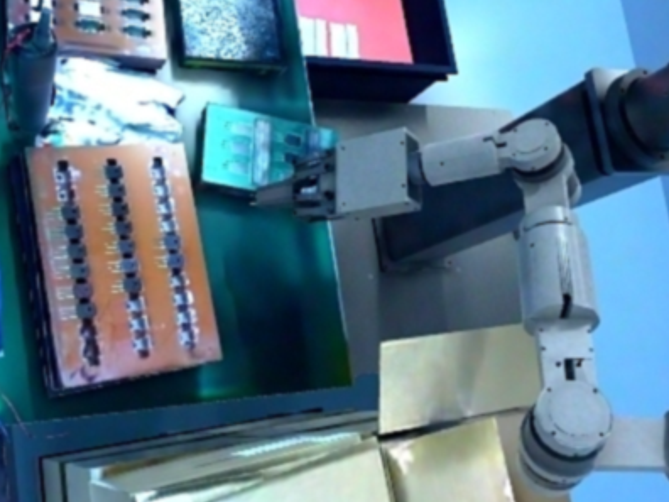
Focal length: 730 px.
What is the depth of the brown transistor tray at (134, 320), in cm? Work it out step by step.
Physical size: about 28.3 cm
Edges: (103, 145), (141, 374)
Apparent size = sqrt((141 - 103)^2 + (374 - 145)^2) = 232 px
Distance = focal length * physical size / apparent size = 730 * 28.3 / 232 = 89.0 cm
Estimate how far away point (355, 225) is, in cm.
148.3
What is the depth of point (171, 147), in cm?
94.2
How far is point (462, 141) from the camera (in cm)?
81.0
